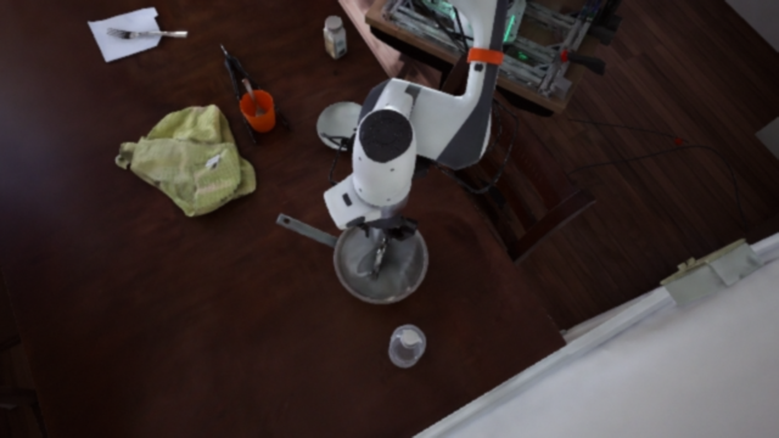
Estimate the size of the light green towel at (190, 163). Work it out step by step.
Actual span ≈ 21.3 cm
Endpoints: (152, 184), (234, 139)
Apparent span = √((234 - 152)² + (184 - 139)²) = 94 px
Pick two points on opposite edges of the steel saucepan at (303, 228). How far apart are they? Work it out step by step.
Actual span ≈ 13.2 cm
Endpoints: (277, 217), (336, 243)
Apparent span = √((336 - 277)² + (243 - 217)²) = 64 px
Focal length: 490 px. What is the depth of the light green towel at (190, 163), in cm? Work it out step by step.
Depth = focal length × actual span / apparent span = 490 × 21.3 / 94 = 111.0 cm
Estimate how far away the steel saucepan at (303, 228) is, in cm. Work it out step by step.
Depth = focal length × actual span / apparent span = 490 × 13.2 / 64 = 101.1 cm
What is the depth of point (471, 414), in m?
0.810
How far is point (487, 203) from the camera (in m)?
1.197
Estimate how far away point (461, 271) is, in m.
1.080
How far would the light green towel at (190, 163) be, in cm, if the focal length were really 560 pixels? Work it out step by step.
Depth = focal length × actual span / apparent span = 560 × 21.3 / 94 = 126.9 cm
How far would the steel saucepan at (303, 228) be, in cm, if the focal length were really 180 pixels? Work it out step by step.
Depth = focal length × actual span / apparent span = 180 × 13.2 / 64 = 37.1 cm
